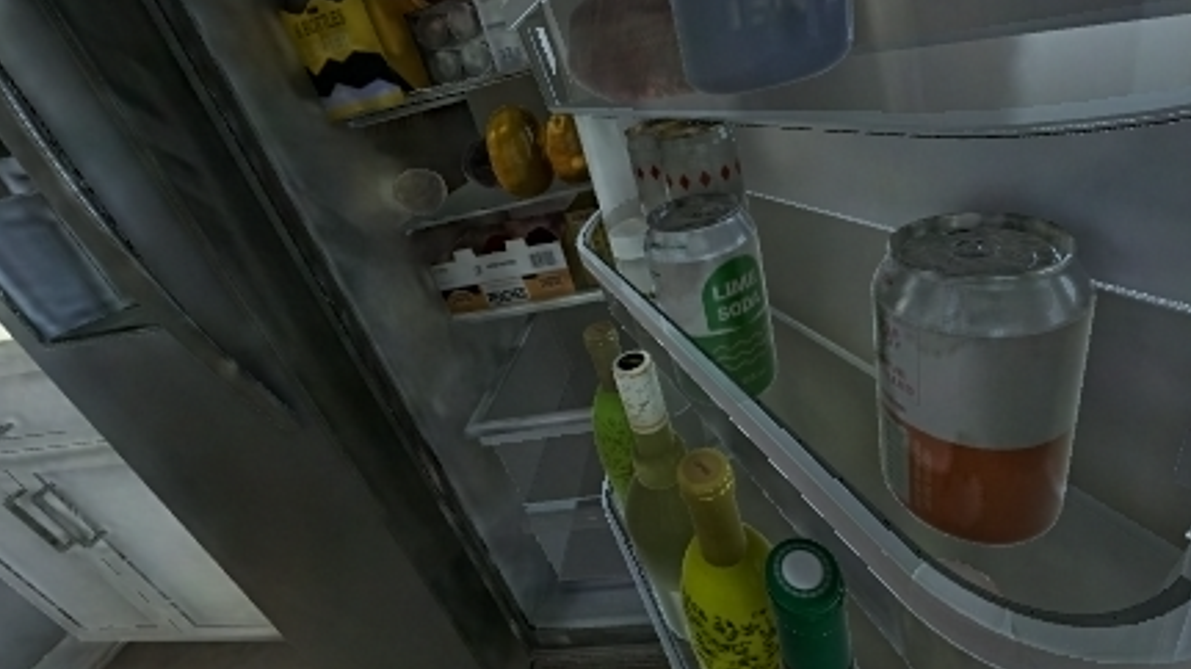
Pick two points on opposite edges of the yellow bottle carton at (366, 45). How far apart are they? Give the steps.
Real span: about 14.4 cm
Endpoints: (304, 64), (411, 33)
Apparent span = sqrt((411 - 304)^2 + (64 - 33)^2) = 111 px
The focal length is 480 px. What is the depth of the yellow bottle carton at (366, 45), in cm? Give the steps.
Depth = focal length * real span / apparent span = 480 * 14.4 / 111 = 62.3 cm
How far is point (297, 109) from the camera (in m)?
0.620
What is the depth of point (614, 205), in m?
0.445
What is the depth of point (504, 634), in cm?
90.6
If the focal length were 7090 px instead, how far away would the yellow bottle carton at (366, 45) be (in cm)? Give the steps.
Depth = focal length * real span / apparent span = 7090 * 14.4 / 111 = 919.8 cm
